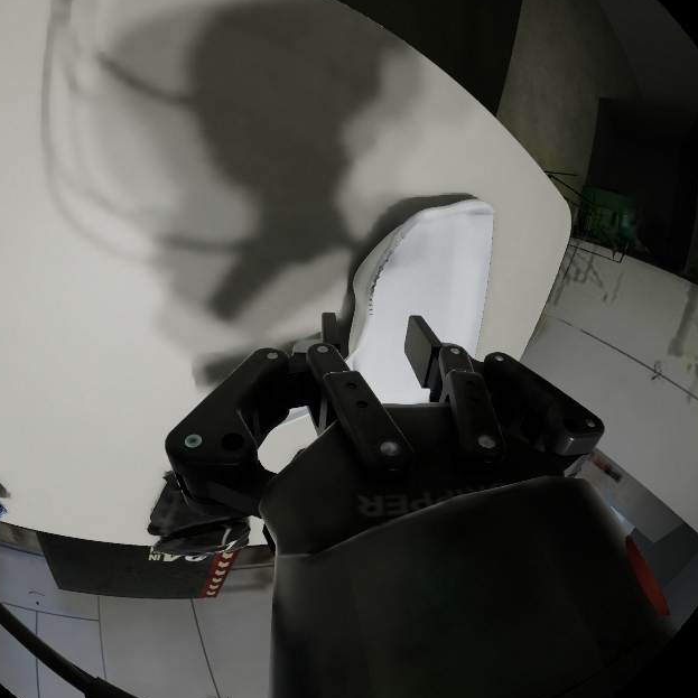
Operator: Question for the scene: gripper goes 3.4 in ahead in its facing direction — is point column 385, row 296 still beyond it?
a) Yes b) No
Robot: a
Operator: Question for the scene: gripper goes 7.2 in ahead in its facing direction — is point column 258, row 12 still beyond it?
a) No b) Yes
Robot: a
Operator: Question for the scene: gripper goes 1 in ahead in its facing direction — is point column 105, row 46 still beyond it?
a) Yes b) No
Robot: a
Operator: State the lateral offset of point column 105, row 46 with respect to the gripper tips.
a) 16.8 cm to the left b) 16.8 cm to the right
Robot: a
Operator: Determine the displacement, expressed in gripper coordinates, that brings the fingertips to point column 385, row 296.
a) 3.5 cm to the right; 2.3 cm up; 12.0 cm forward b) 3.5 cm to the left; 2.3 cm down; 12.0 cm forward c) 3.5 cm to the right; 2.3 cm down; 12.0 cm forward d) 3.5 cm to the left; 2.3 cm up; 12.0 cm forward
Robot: c
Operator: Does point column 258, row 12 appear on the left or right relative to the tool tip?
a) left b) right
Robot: a
